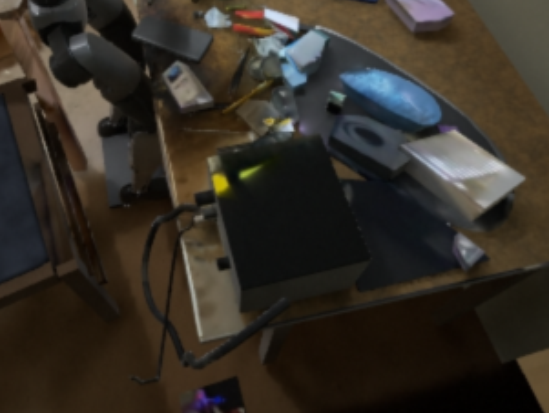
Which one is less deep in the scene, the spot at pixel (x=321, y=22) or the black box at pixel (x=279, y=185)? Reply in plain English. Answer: The nearer one is the black box at pixel (x=279, y=185).
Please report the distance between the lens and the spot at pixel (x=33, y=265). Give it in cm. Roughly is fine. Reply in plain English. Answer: That's 101 centimetres.
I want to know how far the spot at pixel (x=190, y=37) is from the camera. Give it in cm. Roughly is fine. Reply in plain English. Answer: The depth is 97 centimetres.
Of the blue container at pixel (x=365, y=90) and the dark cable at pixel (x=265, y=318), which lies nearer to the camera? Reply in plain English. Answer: The dark cable, it seems.
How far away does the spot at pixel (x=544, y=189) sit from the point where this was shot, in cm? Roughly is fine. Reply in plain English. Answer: 91 centimetres.
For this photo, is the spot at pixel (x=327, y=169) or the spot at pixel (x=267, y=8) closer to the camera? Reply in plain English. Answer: That would be the spot at pixel (x=327, y=169).
